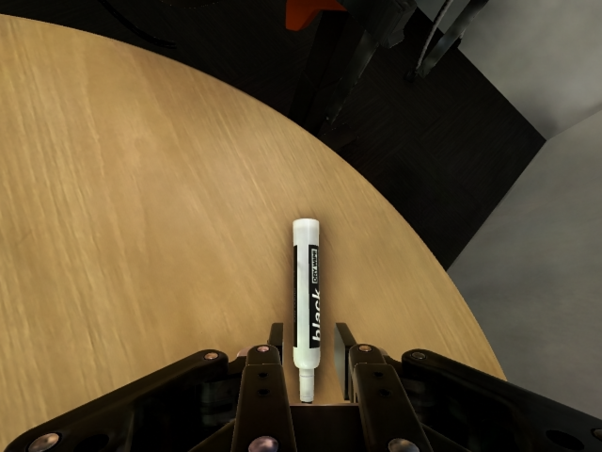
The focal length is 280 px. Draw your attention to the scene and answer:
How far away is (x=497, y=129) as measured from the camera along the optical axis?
1306 millimetres

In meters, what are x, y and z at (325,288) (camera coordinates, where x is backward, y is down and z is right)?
(-0.196, 0.044, 0.017)

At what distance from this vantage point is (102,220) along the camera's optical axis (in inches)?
6.72

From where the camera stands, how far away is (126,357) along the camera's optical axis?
0.156 metres

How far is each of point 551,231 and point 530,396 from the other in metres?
0.925

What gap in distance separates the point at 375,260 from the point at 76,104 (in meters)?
0.237

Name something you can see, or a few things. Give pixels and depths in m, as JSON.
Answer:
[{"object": "white marker", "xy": [306, 268], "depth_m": 0.178}]

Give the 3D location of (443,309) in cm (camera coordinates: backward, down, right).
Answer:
(-21.6, 6.4, 11.0)

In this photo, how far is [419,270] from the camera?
0.720 ft

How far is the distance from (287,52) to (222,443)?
1.289m

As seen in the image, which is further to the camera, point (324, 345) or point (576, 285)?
point (576, 285)

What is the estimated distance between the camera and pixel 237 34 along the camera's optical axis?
3.521 feet

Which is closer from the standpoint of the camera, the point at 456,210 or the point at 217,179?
the point at 217,179

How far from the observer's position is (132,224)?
0.573 feet

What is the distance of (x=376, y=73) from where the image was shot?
1205 millimetres

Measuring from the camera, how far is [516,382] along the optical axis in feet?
1.597

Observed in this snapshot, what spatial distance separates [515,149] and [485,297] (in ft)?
3.057

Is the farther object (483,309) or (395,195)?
(395,195)
